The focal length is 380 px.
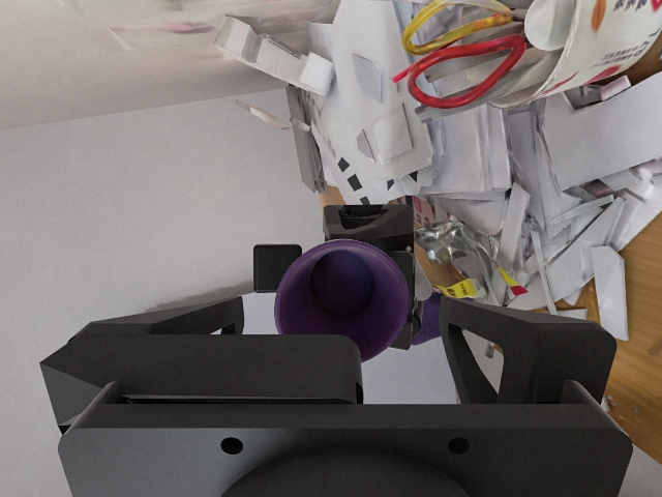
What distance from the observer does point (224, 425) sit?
6.7 centimetres

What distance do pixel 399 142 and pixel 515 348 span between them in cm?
50.0

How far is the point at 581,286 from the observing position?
0.373 metres

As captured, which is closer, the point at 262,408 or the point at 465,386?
the point at 262,408

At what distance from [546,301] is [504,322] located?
36.4 centimetres

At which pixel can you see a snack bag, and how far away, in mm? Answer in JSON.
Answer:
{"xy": [435, 242], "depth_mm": 542}

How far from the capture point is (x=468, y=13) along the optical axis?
324 millimetres

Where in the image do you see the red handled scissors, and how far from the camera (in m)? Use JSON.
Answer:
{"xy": [483, 50], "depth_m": 0.301}

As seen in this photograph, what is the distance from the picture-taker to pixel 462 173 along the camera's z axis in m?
0.460

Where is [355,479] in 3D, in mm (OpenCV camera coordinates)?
(4, 37, 61)

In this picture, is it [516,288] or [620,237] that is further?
[516,288]

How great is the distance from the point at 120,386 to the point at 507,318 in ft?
0.320

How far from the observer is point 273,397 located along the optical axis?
73 mm

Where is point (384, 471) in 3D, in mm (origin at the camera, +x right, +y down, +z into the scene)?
(9, 37, 63)

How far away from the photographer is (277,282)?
0.329 metres

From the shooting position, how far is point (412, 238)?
0.298 metres

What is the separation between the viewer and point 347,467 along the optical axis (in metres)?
0.063

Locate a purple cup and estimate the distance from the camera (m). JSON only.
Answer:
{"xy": [336, 280], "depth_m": 0.244}

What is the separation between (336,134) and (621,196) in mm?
736

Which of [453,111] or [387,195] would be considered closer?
[453,111]

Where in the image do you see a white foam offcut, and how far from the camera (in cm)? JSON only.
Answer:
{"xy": [615, 320], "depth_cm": 34.7}
